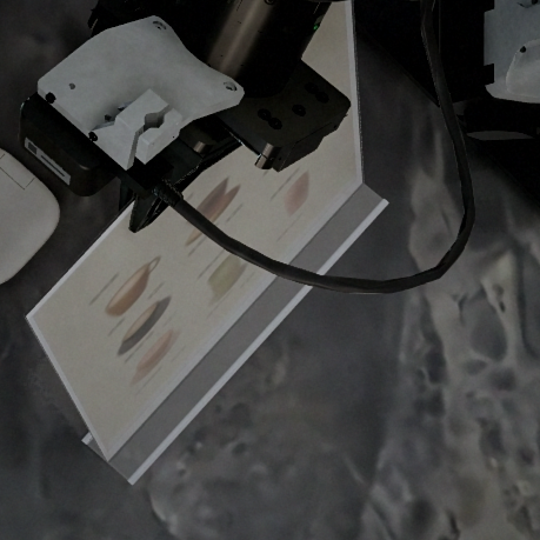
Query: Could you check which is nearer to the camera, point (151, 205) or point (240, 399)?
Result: point (151, 205)
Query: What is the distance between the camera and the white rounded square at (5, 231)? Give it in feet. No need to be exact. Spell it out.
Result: five feet
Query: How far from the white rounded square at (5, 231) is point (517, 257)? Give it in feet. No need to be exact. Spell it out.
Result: one foot
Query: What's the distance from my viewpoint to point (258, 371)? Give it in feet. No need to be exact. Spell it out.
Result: five feet
